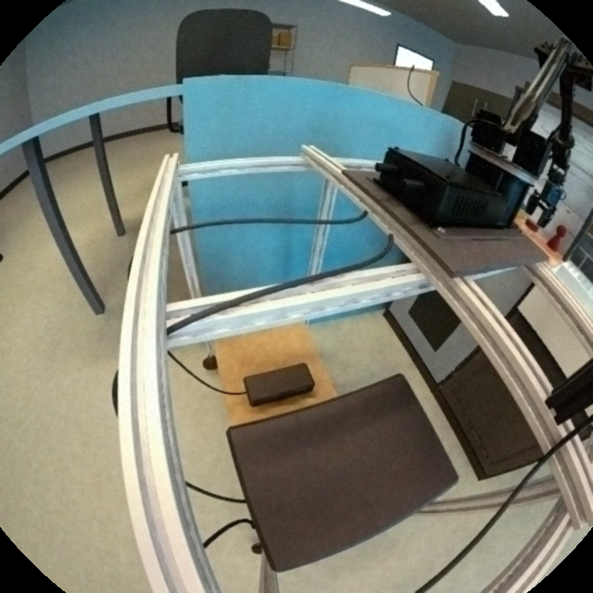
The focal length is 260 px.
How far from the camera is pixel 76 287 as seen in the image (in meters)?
0.862

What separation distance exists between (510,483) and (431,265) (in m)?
0.918

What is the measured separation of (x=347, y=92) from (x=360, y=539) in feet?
2.523

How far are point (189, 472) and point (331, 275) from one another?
0.635 m

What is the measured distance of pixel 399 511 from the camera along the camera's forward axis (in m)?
0.177

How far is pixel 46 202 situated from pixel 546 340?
124.5 cm

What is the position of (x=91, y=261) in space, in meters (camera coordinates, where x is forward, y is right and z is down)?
(0.983, -1.007, -0.170)

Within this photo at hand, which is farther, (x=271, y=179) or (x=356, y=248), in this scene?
(x=356, y=248)

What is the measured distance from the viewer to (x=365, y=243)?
74.7 centimetres

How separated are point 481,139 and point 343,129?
39.1 centimetres

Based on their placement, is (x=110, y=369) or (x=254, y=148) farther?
(x=110, y=369)

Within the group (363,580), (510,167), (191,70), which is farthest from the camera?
(191,70)

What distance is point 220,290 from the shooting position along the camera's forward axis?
0.684 metres

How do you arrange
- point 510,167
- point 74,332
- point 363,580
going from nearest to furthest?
point 510,167 → point 363,580 → point 74,332

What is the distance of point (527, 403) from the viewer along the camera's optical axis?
0.108 m

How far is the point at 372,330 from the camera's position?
2.910ft

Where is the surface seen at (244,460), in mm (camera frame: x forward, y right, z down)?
(209, -50, 155)

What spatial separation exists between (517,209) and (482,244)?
9.8 cm

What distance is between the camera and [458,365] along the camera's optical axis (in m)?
0.617

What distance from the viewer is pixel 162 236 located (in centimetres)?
16.2

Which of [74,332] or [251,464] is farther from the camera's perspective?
[74,332]

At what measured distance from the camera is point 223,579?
319 mm

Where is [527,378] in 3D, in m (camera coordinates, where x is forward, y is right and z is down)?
(0.109, 0.143, 0.051)
